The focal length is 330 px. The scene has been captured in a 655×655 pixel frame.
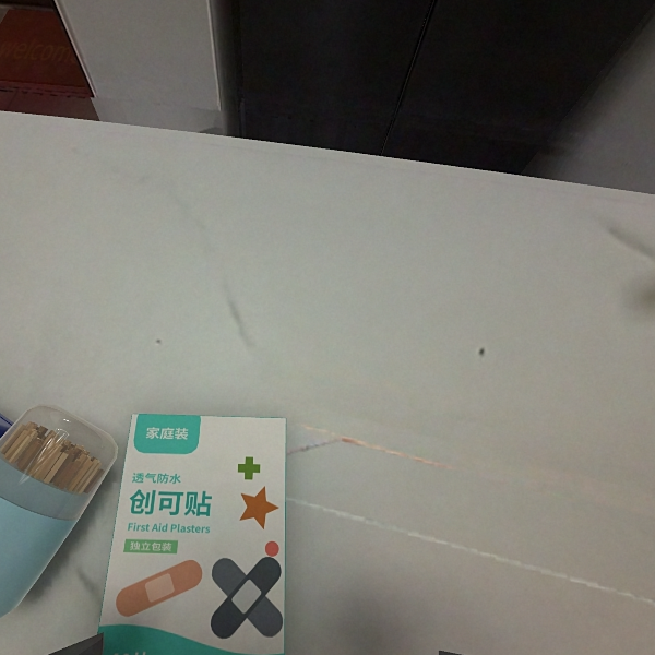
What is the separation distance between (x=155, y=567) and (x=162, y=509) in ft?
0.067

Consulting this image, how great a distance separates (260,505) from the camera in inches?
4.41

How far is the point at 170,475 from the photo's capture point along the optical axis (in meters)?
0.110

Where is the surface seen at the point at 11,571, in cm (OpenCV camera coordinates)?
(-11.5, 9.0, 7.6)

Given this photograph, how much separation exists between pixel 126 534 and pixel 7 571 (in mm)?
42

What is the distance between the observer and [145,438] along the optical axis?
0.115 metres

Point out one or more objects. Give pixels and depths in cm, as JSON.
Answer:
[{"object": "teal white bandage box", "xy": [199, 573], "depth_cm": 9.4}]

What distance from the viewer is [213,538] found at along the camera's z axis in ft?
0.332

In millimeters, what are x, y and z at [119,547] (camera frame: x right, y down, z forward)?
(-80, 86, 91)

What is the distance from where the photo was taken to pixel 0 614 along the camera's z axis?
2.87 inches

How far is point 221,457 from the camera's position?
0.118 meters

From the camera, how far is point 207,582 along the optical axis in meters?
0.093

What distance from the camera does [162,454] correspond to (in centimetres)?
11.3
